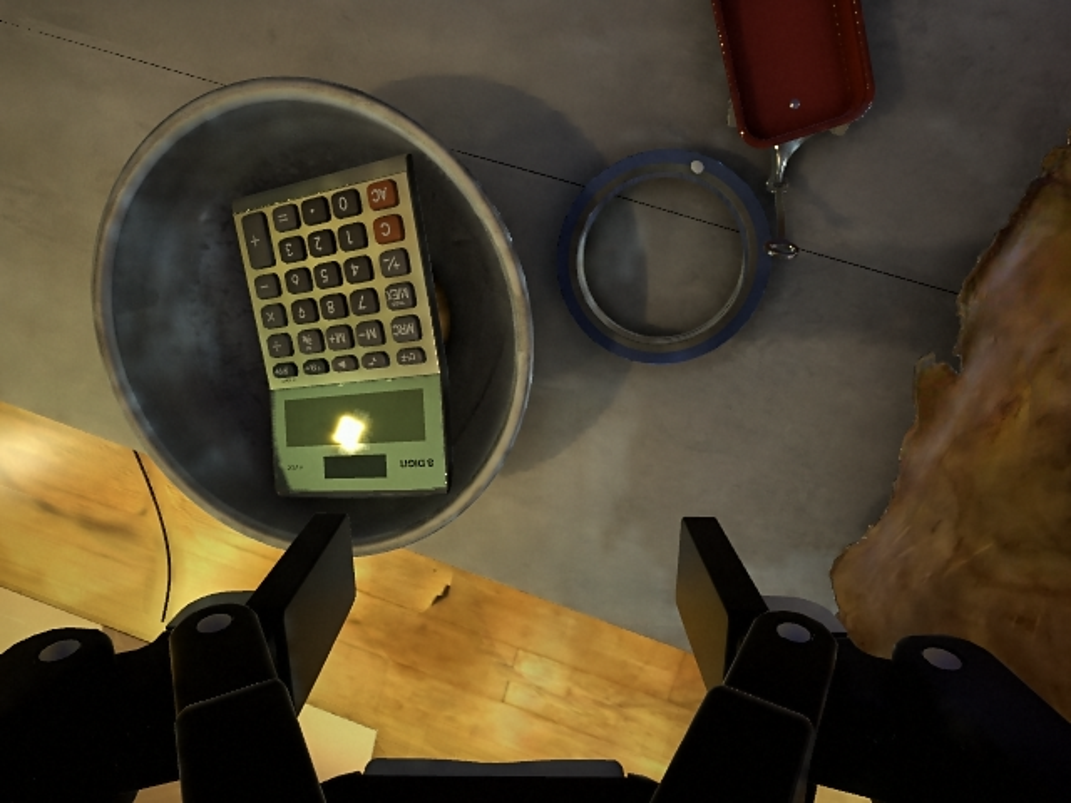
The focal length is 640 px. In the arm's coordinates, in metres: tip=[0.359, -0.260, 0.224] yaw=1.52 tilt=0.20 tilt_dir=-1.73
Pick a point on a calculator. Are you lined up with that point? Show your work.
Calculator: at (392, 398)
Going straight down, the gripper lands at: (600, 372)
Offset right in the picture ≈ -0.085 m
Offset up in the picture ≈ -0.002 m
Picture right, in the arm's axes = (cos(yaw), sin(yaw)) = (cos(1.52), sin(1.52)) = (0.051, 0.999)
Picture up, in the arm's axes = (-sin(yaw), cos(yaw)) = (-0.999, 0.051)
Move = offset right * picture right + offset up * picture up = -0.085 * (0.051, 0.999) + (-0.002) * (-0.999, 0.051) = (-0.002, -0.085) m
Target = tip + move = (0.359, -0.260) + (-0.002, -0.085) = (0.357, -0.345) m
Length of the move = sqrt((-0.002)^2 + (-0.085)^2) = 0.085 m
Lined up (within 0.02 m)? 0.085 >= 0.02, so no
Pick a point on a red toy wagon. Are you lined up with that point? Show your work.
Red toy wagon: at (778, 91)
Going straight down, the gripper lands at: (600, 372)
Offset right in the picture ≈ 0.071 m
Offset up in the picture ≈ 0.125 m
Picture right, in the arm's axes = (cos(yaw), sin(yaw)) = (cos(1.52), sin(1.52)) = (0.051, 0.999)
Picture up, in the arm's axes = (-sin(yaw), cos(yaw)) = (-0.999, 0.051)
Move = offset right * picture right + offset up * picture up = 0.071 * (0.051, 0.999) + 0.125 * (-0.999, 0.051) = (-0.121, 0.077) m
Target = tip + move = (0.359, -0.260) + (-0.121, 0.077) = (0.238, -0.183) m
Length of the move = sqrt((-0.121)^2 + 0.077^2) = 0.143 m
Lined up (within 0.02 m)? 0.143 >= 0.02, so no
